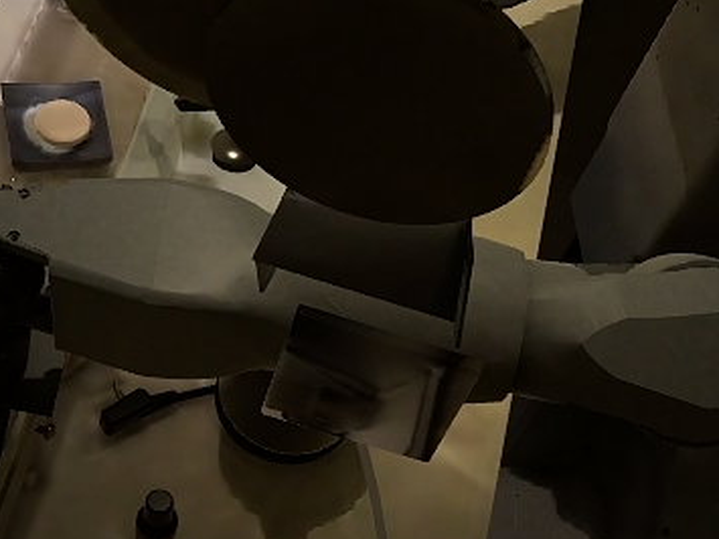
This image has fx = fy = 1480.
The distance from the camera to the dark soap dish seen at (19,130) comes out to 1.35 m.
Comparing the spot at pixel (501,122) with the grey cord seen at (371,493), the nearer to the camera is the spot at pixel (501,122).
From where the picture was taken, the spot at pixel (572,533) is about 1.91 m away.
